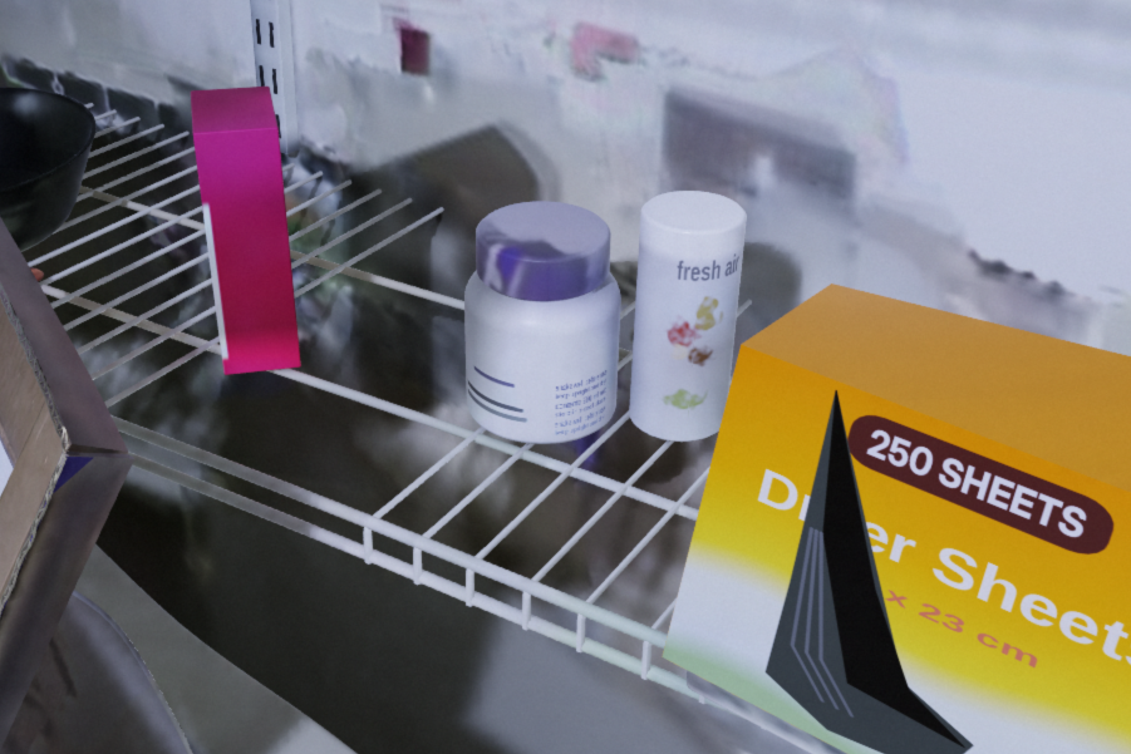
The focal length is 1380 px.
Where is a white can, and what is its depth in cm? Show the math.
Pixel: (686, 326)
Endpoints: (680, 441), (695, 190)
Size in pixels = √((695 − 680)² + (441 − 190)²) = 251 px
True size ≈ 12.0 cm
Depth = focal length × true size / size in pixels = 1380 × 12.0 / 251 = 66.0 cm
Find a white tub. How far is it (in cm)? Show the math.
Pixel: (573, 361)
Endpoints: (465, 356), (618, 358)
Size in pixels = √((618 − 465)² + (358 − 356)²) = 153 px
True size ≈ 7.4 cm
Depth = focal length × true size / size in pixels = 1380 × 7.4 / 153 = 66.7 cm
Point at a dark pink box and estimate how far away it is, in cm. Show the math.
Pixel: (229, 178)
Endpoints: (231, 87), (260, 371)
Size in pixels = √((260 − 231)² + (371 − 87)²) = 285 px
True size ≈ 14.5 cm
Depth = focal length × true size / size in pixels = 1380 × 14.5 / 285 = 70.2 cm
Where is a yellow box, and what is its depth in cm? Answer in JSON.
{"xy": [918, 537], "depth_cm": 41.6}
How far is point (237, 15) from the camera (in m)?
0.943
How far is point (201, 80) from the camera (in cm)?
99.3
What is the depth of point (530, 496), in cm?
98.1
